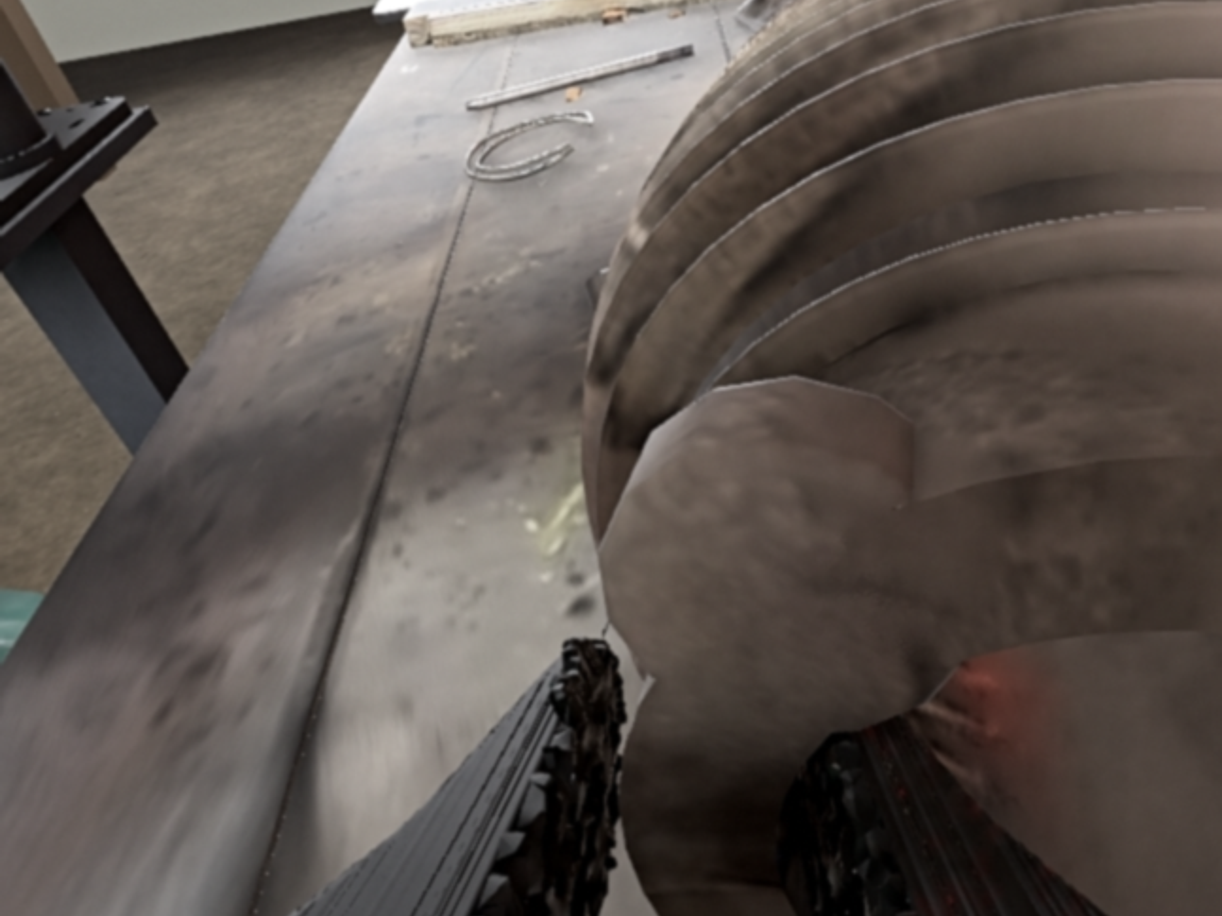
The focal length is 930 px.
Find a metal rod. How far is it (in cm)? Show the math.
Pixel: (548, 84)
Edge pixels: (466, 106), (692, 49)
Apparent size = √((692 − 466)² + (106 − 49)²) = 233 px
Physical size ≈ 12.9 cm
Depth = focal length × physical size ÷ apparent size = 930 × 12.9 ÷ 233 = 51.5 cm
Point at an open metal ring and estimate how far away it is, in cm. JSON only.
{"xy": [531, 123], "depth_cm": 47.7}
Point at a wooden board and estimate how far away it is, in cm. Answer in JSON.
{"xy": [488, 12], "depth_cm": 60.7}
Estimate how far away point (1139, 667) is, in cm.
13.0
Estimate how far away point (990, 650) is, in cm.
6.5
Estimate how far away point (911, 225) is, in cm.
8.5
